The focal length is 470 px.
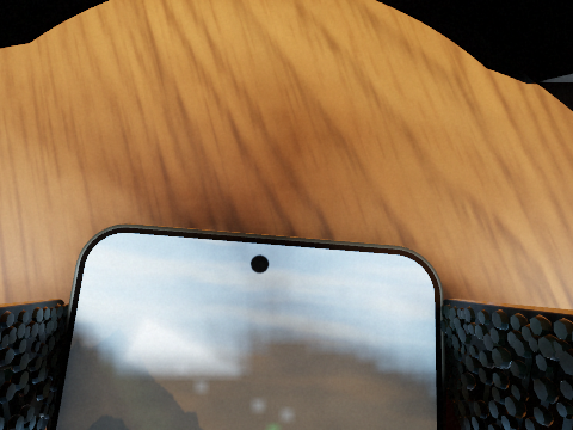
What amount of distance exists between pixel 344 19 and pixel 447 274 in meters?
0.07

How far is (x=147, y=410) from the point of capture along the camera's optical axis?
0.09 meters

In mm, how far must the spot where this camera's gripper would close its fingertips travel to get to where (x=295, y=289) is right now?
13

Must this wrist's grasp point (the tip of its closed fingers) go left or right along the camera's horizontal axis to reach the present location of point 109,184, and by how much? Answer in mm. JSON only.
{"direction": "left", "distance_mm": 36}

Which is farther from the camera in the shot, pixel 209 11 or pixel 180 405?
pixel 209 11

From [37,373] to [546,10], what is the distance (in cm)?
8.9

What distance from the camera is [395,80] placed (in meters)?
0.12

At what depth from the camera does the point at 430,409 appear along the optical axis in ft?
0.30

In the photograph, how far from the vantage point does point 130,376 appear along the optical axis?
8.9 centimetres

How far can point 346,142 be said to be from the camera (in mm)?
116

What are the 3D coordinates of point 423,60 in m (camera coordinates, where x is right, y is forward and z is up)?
(0.034, 0.122, 0.039)

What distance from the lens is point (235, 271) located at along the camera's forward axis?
0.10m

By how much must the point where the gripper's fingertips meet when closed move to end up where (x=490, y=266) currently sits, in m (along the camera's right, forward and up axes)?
(0.052, 0.011, 0.012)

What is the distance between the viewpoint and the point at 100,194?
11.1cm

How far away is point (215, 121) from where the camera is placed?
0.382ft

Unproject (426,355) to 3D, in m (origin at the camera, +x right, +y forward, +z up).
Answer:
(0.027, 0.095, -0.027)

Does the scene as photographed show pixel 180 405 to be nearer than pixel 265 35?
Yes

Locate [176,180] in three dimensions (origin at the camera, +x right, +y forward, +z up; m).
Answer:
(-0.027, 0.112, 0.008)

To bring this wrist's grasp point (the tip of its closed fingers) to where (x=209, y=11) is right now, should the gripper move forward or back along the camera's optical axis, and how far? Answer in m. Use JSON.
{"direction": "forward", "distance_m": 0.026}

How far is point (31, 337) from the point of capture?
77mm

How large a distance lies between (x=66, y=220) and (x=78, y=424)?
4.7 centimetres

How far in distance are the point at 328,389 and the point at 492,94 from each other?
81 mm

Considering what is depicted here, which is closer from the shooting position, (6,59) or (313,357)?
(313,357)

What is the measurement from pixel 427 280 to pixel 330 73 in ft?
0.18

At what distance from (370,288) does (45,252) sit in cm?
7.4
